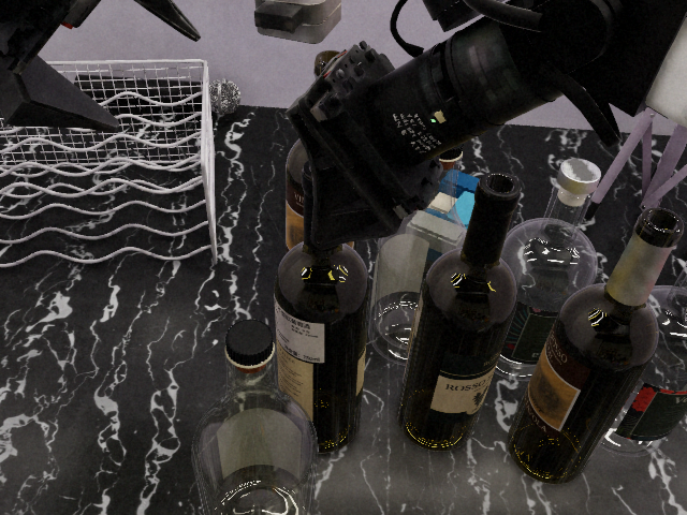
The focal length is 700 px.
What distance is the dark wine bottle @ <572, 379> from the camera at in cm? Digits only.
Answer: 53.5
Tell me whether the clear bottle @ <235, 443> is closer to the camera than the pale purple tripod stand @ <654, 184>.
Answer: yes
How much more distant than the spot at pixel <12, 33> is the spot at pixel <99, 276> in cm? Digits only.
Answer: 35.1
How far are the white wire wine rack @ <210, 222> and the dark wine bottle @ <572, 379> from each other in cm? Digits only.
Answer: 41.0
How far is the clear bottle @ <235, 443> to the spot at pixel <280, 137> in cm? Digits only.
Answer: 60.7
What distance is the white wire wine rack @ <210, 222> from the camera at in cm? Digits only.
Answer: 76.0
The spot at pixel <99, 276> from the spot at pixel <12, 33>, distance in cm? Digits only.
Answer: 39.1
